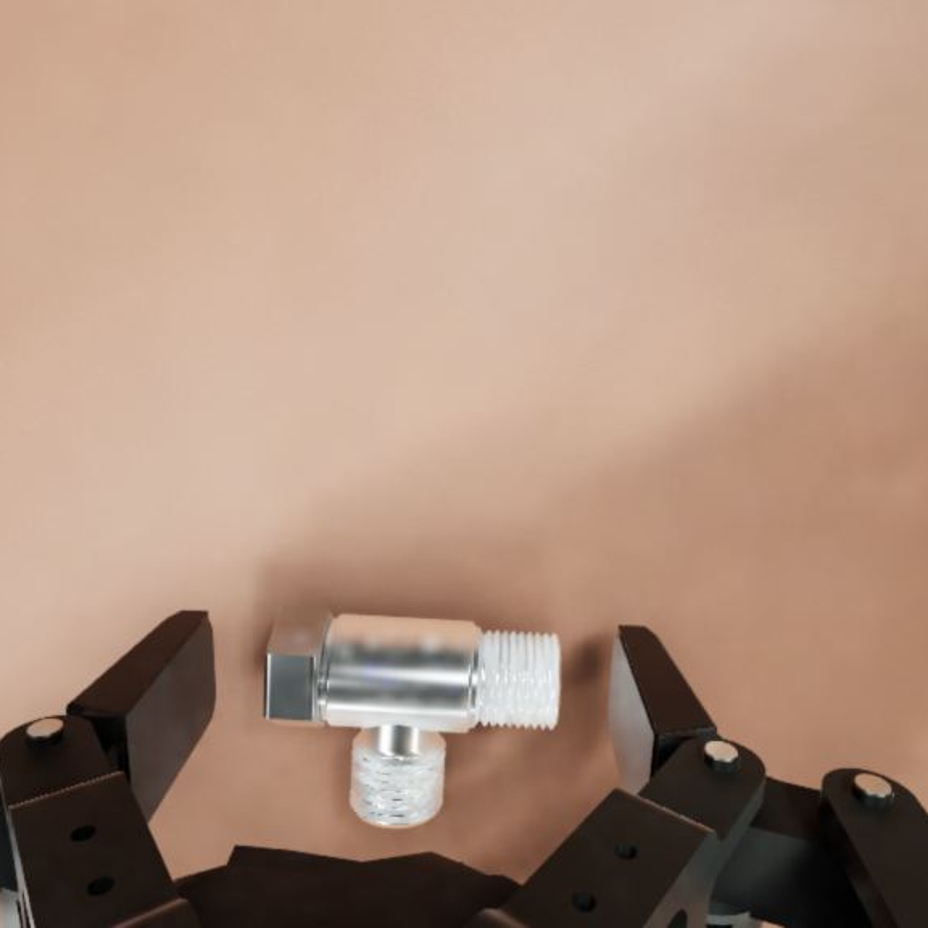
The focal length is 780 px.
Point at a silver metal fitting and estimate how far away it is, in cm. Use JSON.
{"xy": [424, 680], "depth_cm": 14.9}
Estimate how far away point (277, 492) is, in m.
0.17
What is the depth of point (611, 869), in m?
0.08
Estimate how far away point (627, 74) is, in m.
0.16
